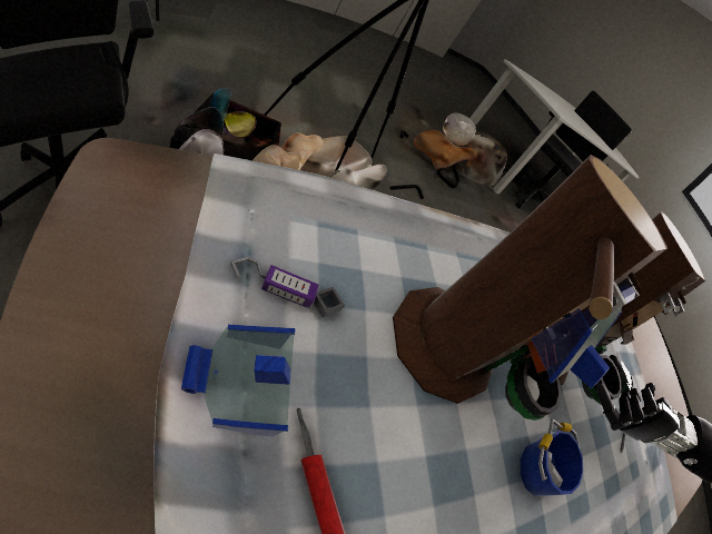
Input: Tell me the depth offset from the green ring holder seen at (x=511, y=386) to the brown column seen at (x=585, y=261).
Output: -10.6cm
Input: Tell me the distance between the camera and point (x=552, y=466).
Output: 35.1cm
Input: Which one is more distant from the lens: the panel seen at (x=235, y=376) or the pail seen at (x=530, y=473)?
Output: the pail
